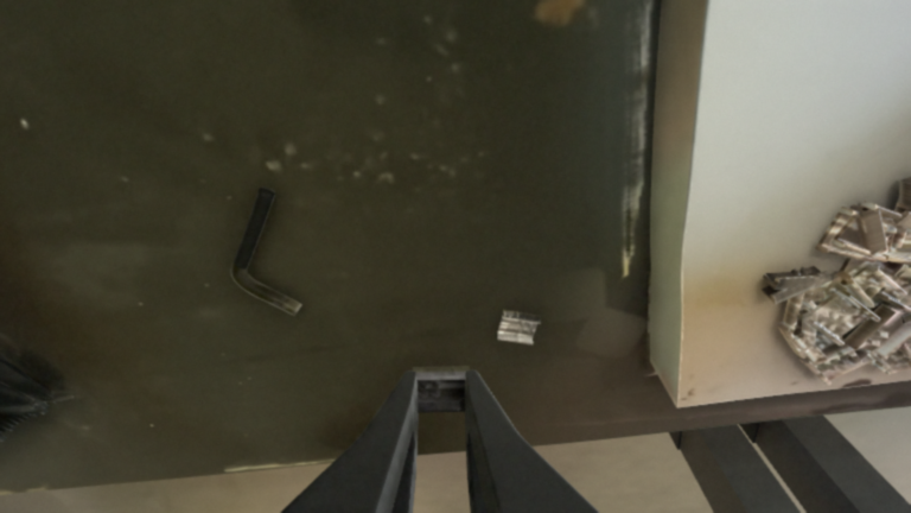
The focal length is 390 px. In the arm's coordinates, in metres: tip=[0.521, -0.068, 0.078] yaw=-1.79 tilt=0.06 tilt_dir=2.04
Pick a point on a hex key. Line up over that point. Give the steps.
Hex key: at (252, 240)
Spot straight below the gripper: (448, 285)
Error right in the picture ≈ -0.071 m
Error up in the picture ≈ 0.020 m
Picture right, in the arm's axes = (cos(yaw), sin(yaw)) = (cos(-1.79), sin(-1.79)) = (-0.217, -0.976)
Picture up, in the arm's axes = (-sin(yaw), cos(yaw)) = (0.976, -0.217)
Move = error right · picture right + error up · picture up = -0.071 · (-0.217, -0.976) + 0.020 · (0.976, -0.217) = (0.035, 0.065) m
Target = tip + move = (0.521, -0.068) + (0.035, 0.065) = (0.556, -0.003) m
Length of the move = √(0.035² + 0.065²) = 0.074 m
Lined up to begin with (within 0.02 m)? 0.074 ≥ 0.02, so no
